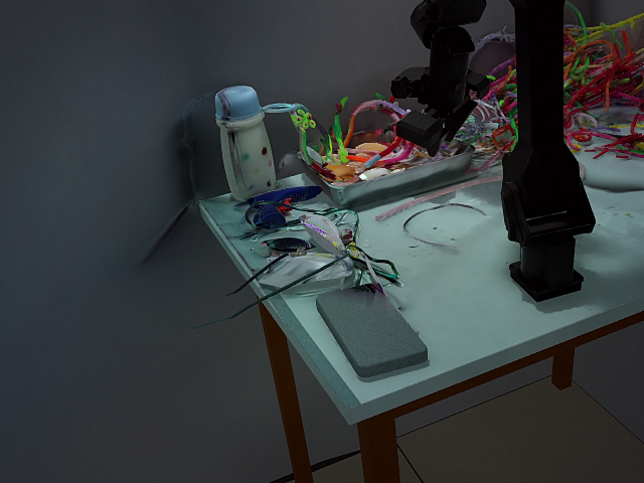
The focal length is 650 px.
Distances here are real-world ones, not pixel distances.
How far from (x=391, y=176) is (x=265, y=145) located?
213mm

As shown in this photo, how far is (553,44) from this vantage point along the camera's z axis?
67.9 cm

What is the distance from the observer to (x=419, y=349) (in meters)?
0.697

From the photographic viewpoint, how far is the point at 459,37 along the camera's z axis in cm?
90.4

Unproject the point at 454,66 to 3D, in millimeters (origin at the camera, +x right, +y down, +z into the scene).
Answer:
(191, -252, 944)

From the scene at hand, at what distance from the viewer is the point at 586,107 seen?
1162 millimetres

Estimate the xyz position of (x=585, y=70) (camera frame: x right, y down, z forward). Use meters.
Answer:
(0.475, -0.308, 1.181)

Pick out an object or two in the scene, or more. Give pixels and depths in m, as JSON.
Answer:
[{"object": "white bottle", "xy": [253, 141], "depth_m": 1.046}, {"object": "metal tray", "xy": [388, 182], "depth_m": 1.035}, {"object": "grey rectangular block", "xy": [366, 339], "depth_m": 0.722}, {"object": "dark looped cord", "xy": [323, 213], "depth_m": 0.989}]

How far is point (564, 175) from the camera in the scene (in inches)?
28.67

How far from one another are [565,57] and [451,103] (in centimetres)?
34.6

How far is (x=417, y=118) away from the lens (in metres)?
0.983

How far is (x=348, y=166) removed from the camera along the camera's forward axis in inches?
42.67

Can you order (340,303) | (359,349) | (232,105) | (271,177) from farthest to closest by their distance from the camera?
(271,177) → (232,105) → (340,303) → (359,349)

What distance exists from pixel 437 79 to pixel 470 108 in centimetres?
10.6

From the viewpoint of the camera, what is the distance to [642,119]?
119.0 cm

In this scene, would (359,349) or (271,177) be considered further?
(271,177)

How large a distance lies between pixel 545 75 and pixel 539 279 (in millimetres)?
233

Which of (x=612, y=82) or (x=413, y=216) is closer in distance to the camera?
(x=413, y=216)
